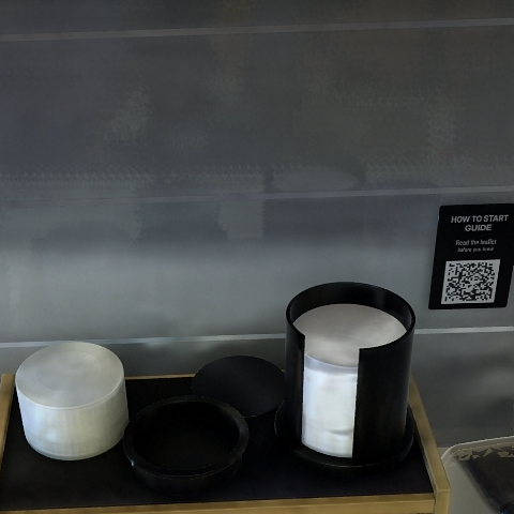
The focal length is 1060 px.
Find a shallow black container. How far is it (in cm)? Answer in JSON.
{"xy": [197, 428], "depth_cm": 61.7}
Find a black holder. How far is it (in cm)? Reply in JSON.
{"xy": [389, 402], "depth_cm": 56.6}
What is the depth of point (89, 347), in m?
0.625
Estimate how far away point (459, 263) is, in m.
0.650
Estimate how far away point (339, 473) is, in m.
0.581
